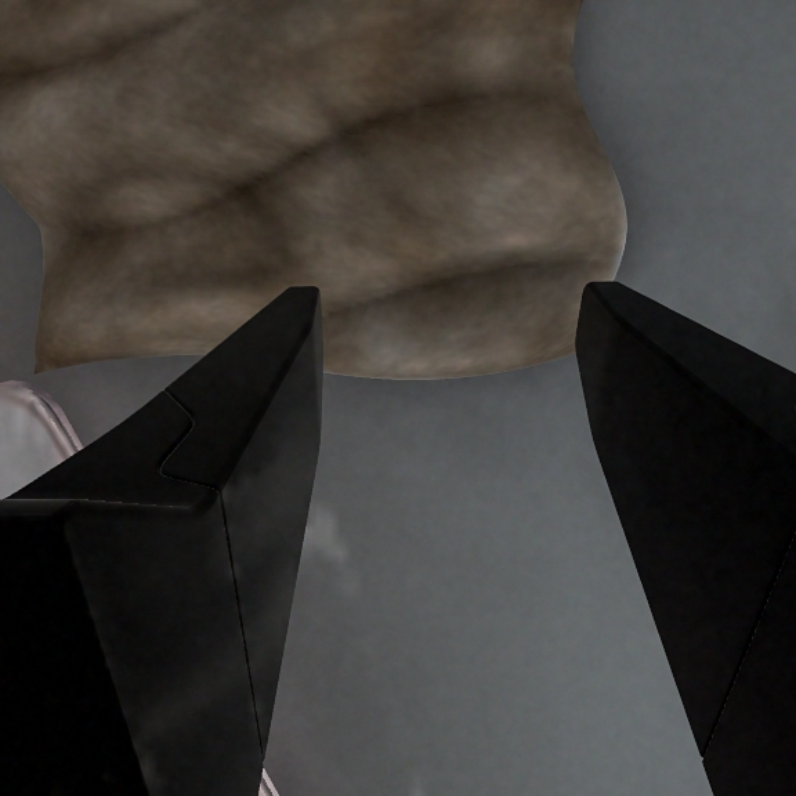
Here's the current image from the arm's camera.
(1) Find the left/right offset of point (x=83, y=73) relative to the tips of the gripper. No need to be exact.
Solution: Left: 7 cm.
(2) Is point (x=485, y=29) on the gripper's right or left side?
Solution: Right.
(3) What's the horizontal offset of point (x=333, y=253) from the tool tip in this view? No need to be exact.
Solution: Left: 2 cm.
(4) Along the gripper's axis, how far is point (x=83, y=73) ahead of the jaws? No need to be exact.
Solution: 9 cm.
